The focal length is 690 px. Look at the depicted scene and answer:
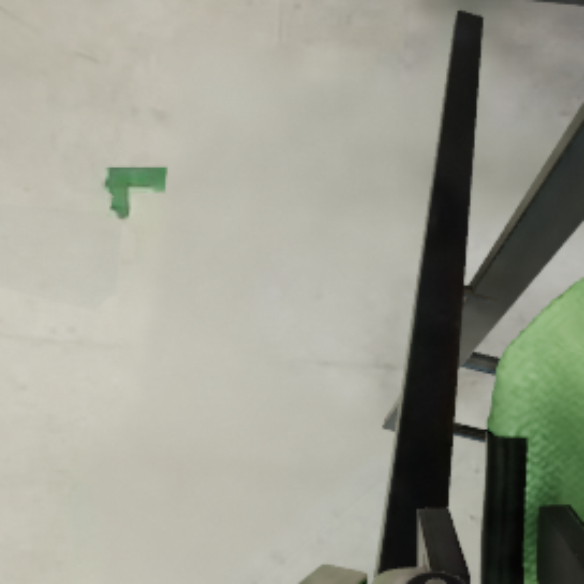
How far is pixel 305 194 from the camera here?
2.860ft

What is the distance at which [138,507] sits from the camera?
92.1 cm

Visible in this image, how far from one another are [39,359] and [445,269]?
2.067 feet

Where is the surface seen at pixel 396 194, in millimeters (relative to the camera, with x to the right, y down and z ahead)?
(129, -112, 862)

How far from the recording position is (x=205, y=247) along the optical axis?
2.911 ft

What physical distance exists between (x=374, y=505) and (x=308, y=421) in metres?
0.148

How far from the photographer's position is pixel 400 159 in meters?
0.859

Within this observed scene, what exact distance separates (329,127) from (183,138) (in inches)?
6.83

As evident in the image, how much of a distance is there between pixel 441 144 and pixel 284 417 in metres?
0.436

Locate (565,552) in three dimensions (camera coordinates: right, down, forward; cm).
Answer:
(5.7, 5.4, 13.1)

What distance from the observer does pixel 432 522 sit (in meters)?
0.146

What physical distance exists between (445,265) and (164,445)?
22.30 inches

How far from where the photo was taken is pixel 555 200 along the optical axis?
0.345 meters

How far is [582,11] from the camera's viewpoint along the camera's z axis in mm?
830

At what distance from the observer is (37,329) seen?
0.914m

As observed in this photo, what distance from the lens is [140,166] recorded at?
34.94 inches

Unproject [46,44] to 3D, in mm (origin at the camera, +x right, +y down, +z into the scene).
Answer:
(-275, -271, 887)

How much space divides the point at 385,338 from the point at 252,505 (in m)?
0.291
